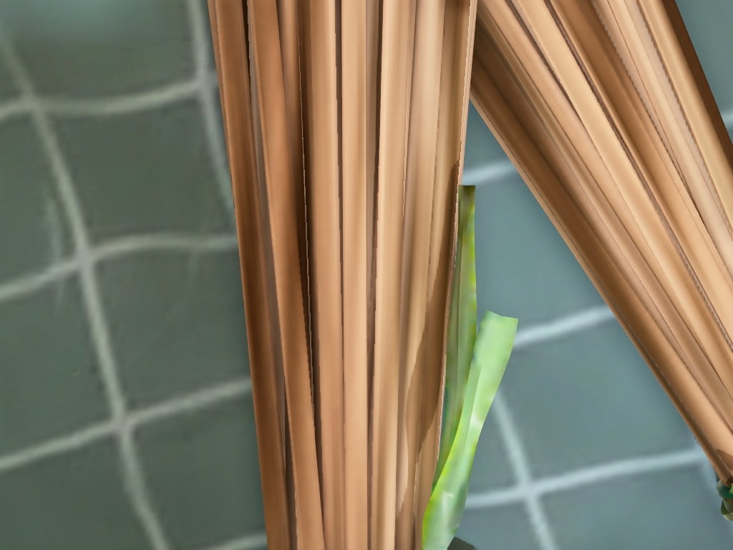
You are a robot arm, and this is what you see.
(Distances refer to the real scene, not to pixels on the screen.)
What distance is there between the point at (353,338) and the point at (395,485)? Reply in plain English.

Measured in 3D, the distance from the point at (353,338) to the point at (395,485) is 0.031 m.

What's the z-distance of the point at (716,131) from the camera? Reply in plain English.

The point at (716,131) has a depth from the camera of 0.186 m.

How much distance lies between the point at (716,131) and the point at (379,84), point to point? Reply in plain English.

The direct distance between the point at (716,131) and the point at (379,84) works out to 0.073 m.

Measure the straight-line distance from the point at (501,10) to the point at (696,117). Reply in plain English.

The real-world distance between the point at (501,10) and the point at (696,117) is approximately 0.047 m.

How far into the scene is the point at (700,292), counting from the camera? Reply in plain English.

The point at (700,292) is at a depth of 0.192 m.

How far off is the point at (395,485) from whoever took this picture? Reply in plain English.

Measured from the camera, the point at (395,485) is 0.176 m away.

